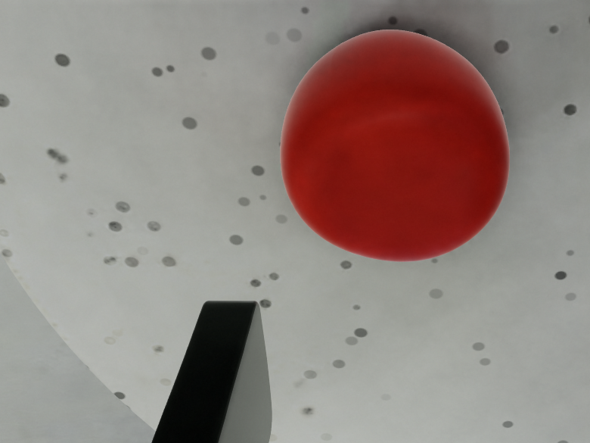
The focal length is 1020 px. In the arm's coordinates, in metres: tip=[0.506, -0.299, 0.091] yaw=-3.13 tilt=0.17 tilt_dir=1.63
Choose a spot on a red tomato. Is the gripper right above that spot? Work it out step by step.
Red tomato: pixel (368, 113)
Where the gripper would land: (514, 0)
Gap right in the image ≈ -0.029 m
Gap up in the image ≈ -0.004 m
Image right, in the arm's axes = (cos(yaw), sin(yaw)) = (cos(-3.13), sin(-3.13)) = (-1.000, -0.012)
Image up, in the arm's axes = (-sin(yaw), cos(yaw)) = (0.012, -1.000)
Move = gap right * image right + gap up * image up = -0.029 * (-1.000, -0.012) + (-0.004) * (0.012, -1.000) = (0.029, 0.004) m
Target = tip + move = (0.506, -0.299) + (0.029, 0.004) = (0.535, -0.295) m
Distance to move = sqrt(0.029^2 + 0.004^2) = 0.029 m
Lined up (within 0.02 m)? 0.029 >= 0.02, so no
